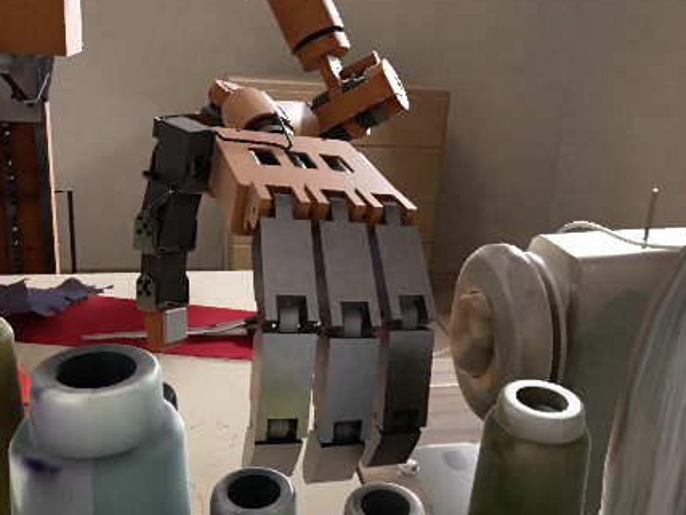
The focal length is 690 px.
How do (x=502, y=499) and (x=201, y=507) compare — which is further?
(x=201, y=507)

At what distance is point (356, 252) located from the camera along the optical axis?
42.1 cm

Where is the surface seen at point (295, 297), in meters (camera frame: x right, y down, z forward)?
(-0.027, 0.023, 0.397)

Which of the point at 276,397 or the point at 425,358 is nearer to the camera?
the point at 276,397

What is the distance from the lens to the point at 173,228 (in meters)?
0.509

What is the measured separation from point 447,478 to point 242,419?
18.6cm

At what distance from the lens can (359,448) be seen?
1.370 ft

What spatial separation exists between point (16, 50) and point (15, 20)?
4.0cm

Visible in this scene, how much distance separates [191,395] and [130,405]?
1.268 feet

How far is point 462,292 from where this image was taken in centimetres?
53.2

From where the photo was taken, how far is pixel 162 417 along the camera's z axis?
0.852 feet

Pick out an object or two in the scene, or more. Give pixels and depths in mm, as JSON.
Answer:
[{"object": "dark slate-blue cloth", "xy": [12, 294], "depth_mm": 719}, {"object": "dark olive tapered cylinder", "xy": [550, 472], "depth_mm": 350}]

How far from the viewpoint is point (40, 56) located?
1124mm

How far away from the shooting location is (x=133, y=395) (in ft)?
0.786

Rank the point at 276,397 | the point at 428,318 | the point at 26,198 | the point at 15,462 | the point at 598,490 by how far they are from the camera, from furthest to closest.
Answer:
the point at 26,198 > the point at 598,490 > the point at 428,318 > the point at 276,397 > the point at 15,462

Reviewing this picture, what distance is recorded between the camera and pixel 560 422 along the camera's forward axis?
34.9 centimetres

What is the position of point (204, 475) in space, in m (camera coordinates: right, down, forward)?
(-0.101, 0.159, 0.508)

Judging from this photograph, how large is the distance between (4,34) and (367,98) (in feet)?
1.647
